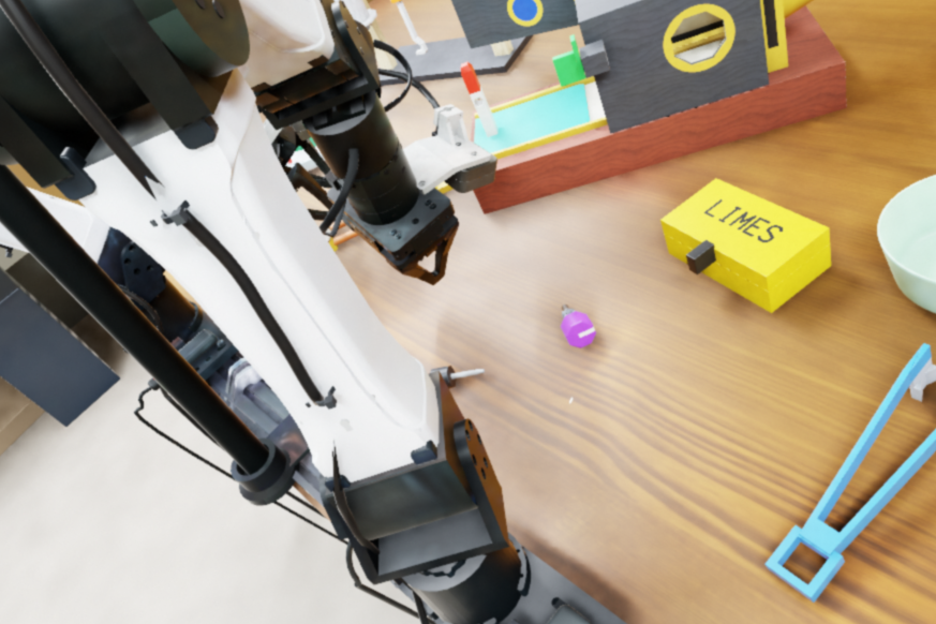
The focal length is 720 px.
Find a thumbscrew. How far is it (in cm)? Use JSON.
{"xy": [578, 338], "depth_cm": 59.7}
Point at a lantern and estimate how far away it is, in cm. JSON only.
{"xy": [773, 59], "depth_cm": 67.7}
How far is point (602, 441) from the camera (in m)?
0.54
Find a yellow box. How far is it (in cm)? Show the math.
Location: (769, 249)
Edges: (677, 207), (815, 278)
Size in pixels = √((815 - 677)² + (278 - 207)²) = 155 px
Actual size ≈ 12.5 cm
Distance from the camera = focal length × actual size / size in pixels = 720 × 12.5 / 155 = 58.1 cm
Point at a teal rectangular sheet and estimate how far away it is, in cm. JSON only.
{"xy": [554, 119], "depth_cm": 76.6}
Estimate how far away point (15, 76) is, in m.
0.22
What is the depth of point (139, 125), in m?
0.25
